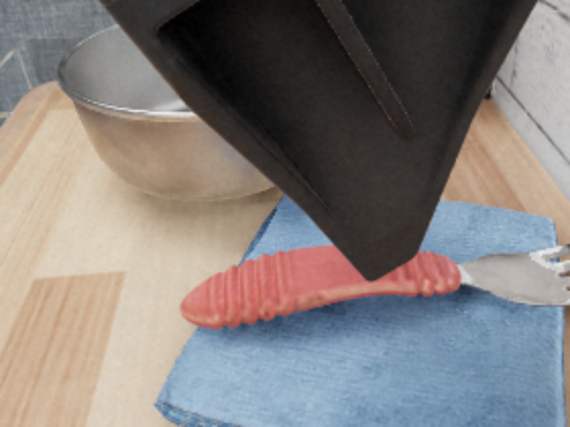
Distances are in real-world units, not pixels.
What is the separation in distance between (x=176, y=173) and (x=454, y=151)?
0.142 metres

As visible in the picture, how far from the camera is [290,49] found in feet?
0.316

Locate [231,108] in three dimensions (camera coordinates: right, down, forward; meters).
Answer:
(-0.008, -0.015, 0.089)

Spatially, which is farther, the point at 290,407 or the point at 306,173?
the point at 290,407

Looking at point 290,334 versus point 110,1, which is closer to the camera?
point 110,1

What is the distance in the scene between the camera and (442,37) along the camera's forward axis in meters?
0.099

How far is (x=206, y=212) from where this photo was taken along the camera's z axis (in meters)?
0.252

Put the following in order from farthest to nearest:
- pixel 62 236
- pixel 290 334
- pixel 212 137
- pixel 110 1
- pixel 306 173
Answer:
pixel 62 236 → pixel 212 137 → pixel 290 334 → pixel 306 173 → pixel 110 1

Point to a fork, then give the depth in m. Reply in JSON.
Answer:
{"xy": [292, 289], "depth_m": 0.183}

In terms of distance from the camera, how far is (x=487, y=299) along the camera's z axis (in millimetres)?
193

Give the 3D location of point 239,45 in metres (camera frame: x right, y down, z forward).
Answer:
(-0.007, -0.026, 0.095)

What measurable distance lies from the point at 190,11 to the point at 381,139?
4.0 centimetres

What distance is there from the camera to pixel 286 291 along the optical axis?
0.598ft

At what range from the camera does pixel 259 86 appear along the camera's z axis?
0.326ft

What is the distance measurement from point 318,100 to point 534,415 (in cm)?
10.6

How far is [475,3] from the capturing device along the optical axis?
0.096 m

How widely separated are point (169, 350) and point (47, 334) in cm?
4.0

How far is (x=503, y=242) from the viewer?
21.4cm
